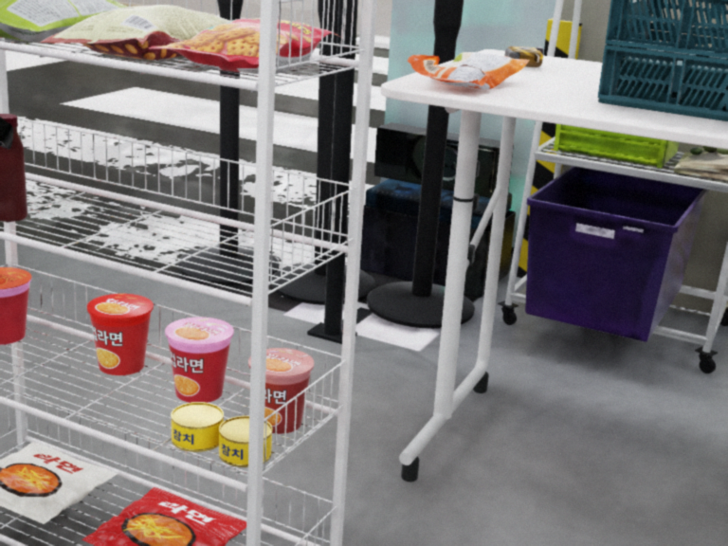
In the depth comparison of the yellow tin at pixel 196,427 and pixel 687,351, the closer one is the yellow tin at pixel 196,427.
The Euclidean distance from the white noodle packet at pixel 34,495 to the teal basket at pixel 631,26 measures 1.31 m.
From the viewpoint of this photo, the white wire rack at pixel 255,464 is 1.33 m away.
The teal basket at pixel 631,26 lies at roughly 1.80 m from the camera.
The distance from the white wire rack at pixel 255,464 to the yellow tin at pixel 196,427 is 0.13 m.
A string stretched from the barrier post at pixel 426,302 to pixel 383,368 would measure 0.36 m.
